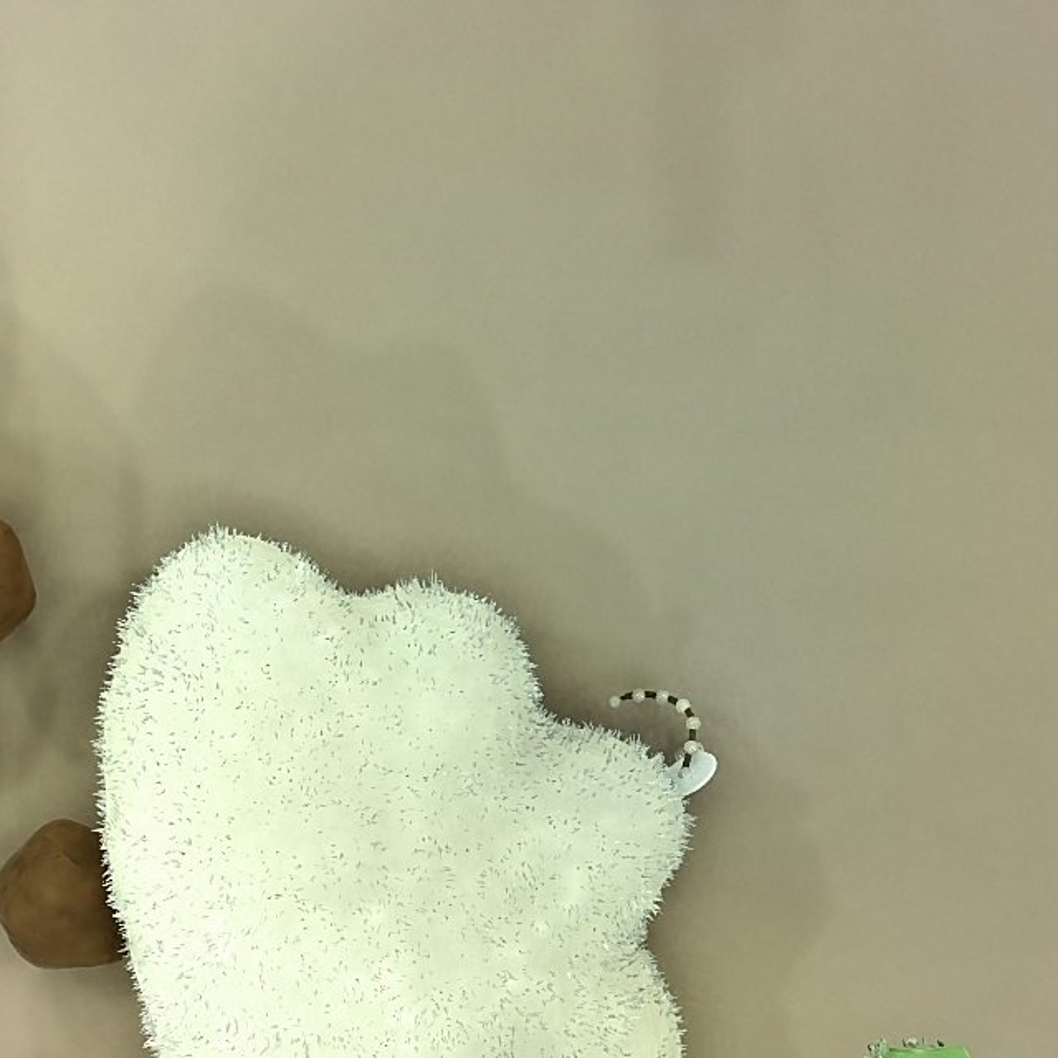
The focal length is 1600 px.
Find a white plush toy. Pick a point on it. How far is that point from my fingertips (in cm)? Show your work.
Where the fingertips would meet: pixel (380, 1055), depth ≈ 15.4 cm
White plush toy: pixel (286, 855), depth ≈ 18.1 cm
Ahead = object depth - fingertip depth = 18.1 - 15.4 = 2.7 cm
Right of the fingertips ≈ -1.2 cm
Down from the fingertips ≈ -1.4 cm
Distance = √(ahead² + right² + down²) = √(2.7² + (-1.2)² + (-1.4)²) = 3.3 cm
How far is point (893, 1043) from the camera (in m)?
0.230
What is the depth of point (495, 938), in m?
0.187
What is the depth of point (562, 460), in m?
0.219
